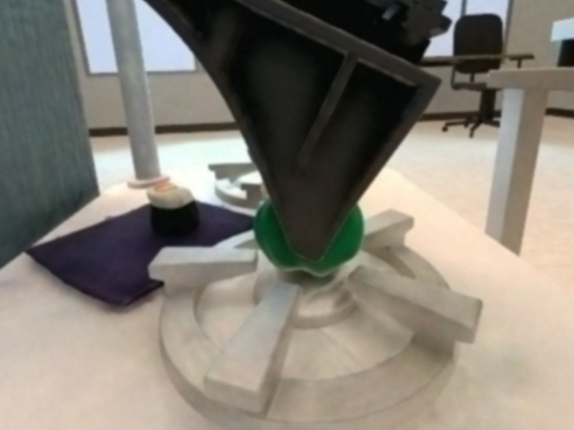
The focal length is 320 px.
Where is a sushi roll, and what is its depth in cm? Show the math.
Location: (176, 208)
Opposite edges: (171, 183), (176, 236)
Span in pixels = √((176 - 171)² + (236 - 183)²) = 53 px
True span ≈ 3.4 cm
Depth = focal length × true span / span in pixels = 320 × 3.4 / 53 = 20.5 cm
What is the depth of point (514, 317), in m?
0.138
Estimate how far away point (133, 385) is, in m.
0.113
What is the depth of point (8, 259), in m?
0.204
